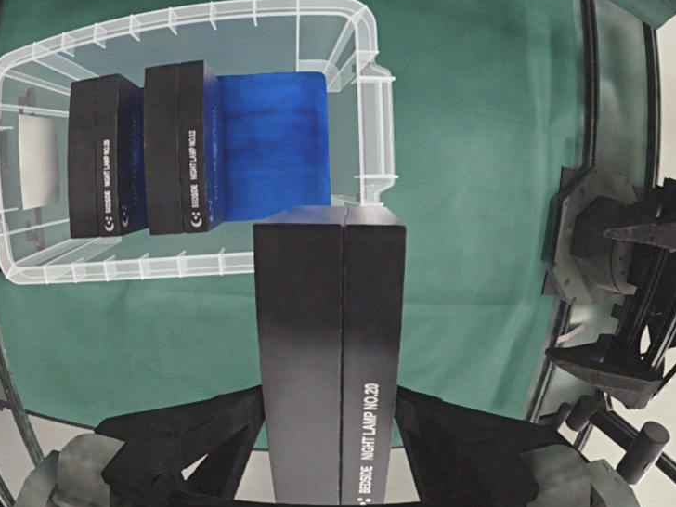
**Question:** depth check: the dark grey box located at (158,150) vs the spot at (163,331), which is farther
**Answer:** spot at (163,331)

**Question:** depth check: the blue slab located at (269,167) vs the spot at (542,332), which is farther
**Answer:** spot at (542,332)

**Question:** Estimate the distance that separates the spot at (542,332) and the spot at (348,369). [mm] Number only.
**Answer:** 480

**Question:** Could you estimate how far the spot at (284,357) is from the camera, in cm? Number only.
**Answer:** 13.0

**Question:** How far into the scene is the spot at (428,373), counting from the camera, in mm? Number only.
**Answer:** 476

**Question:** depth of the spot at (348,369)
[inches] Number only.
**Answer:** 5.1

